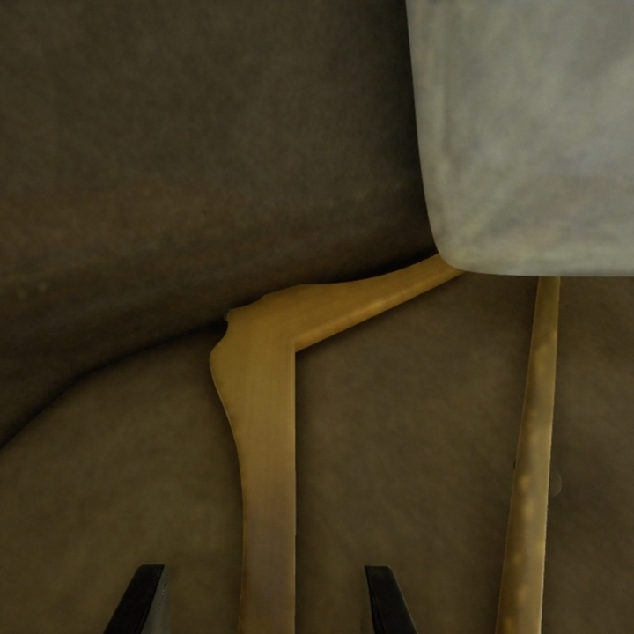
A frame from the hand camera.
What's the left/right, up/down, in/out move that gets the jaws onto the surface at x=315, y=390? -> Relative to the gripper's fingertips, the surface at x=315, y=390 is positioned 0.021 metres to the right, 0.025 metres up and 0.089 metres forward.
Side offset from my fingertips to the wooden hanger near x=248, y=399? -> To line the gripper up with the wooden hanger near x=248, y=399, it needs to move 0.010 metres to the left.
Where's the surface at x=629, y=131 relative to the claw, left or right? -> Relative to the end effector, the surface at x=629, y=131 falls on the right.
Question for the scene: gripper goes 0.03 metres ahead in its facing direction — is the wooden hanger near x=248, y=399 still beyond it? -> Yes.
